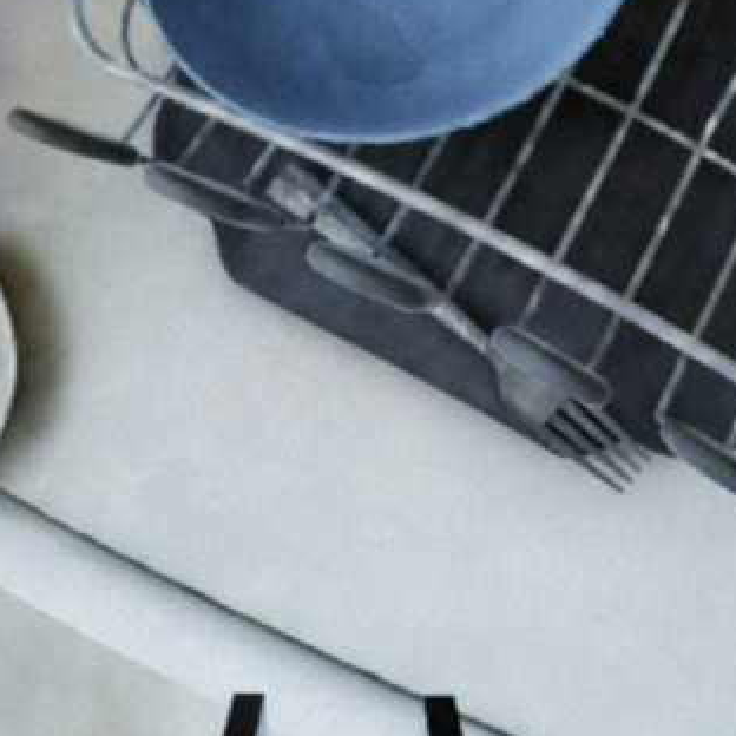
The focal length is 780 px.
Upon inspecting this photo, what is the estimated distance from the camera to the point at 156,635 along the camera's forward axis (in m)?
0.343

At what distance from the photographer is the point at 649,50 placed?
318mm

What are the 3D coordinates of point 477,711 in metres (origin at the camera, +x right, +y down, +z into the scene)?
(0.052, 0.158, 0.336)

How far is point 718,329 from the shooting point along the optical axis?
30.9 cm

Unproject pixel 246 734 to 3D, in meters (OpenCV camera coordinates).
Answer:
(-0.023, 0.069, 0.135)

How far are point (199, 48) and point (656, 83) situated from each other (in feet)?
0.641

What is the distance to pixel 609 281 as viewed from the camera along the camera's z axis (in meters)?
0.317

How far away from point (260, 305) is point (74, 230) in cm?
11.0

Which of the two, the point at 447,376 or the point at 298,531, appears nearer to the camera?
the point at 447,376

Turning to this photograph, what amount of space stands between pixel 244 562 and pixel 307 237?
0.153 metres

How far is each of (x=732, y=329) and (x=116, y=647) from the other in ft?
1.048

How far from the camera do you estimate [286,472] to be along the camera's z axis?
1.165ft

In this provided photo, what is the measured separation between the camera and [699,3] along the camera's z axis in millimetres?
315

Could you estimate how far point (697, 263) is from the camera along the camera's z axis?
0.311 metres

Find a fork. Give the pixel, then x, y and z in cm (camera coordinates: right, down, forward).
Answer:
(522,395), at (6.4, 1.1, 31.8)

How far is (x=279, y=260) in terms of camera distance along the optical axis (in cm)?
33.9
